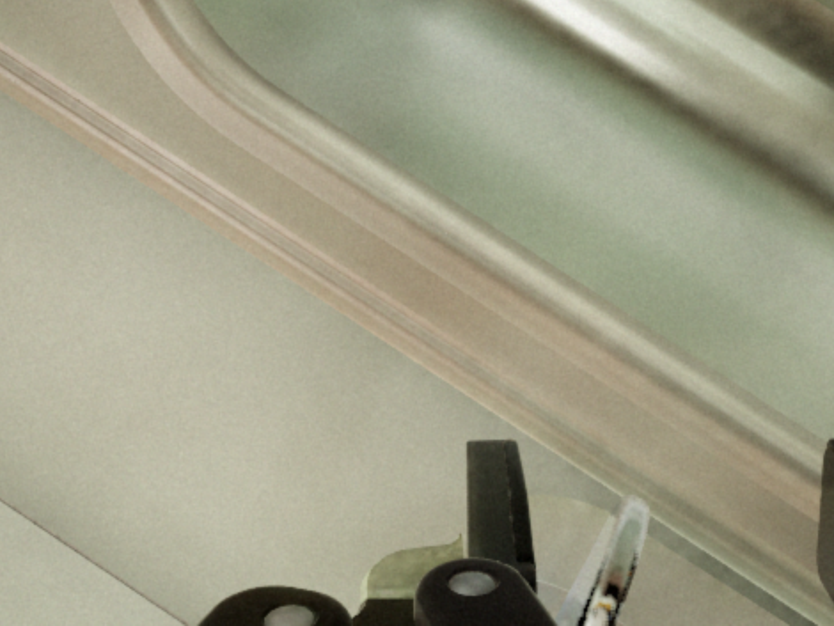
Out of the point at 637,401 and the point at 169,419, the TCP is closer to the point at 637,401.
In the wrist camera frame, the gripper points at the point at 786,543 by going down.
Counting only the direction the gripper points, the point at 786,543 is ahead of the jaw tips by seven centimetres.
To line up with the point at 786,543, the gripper must shift right.
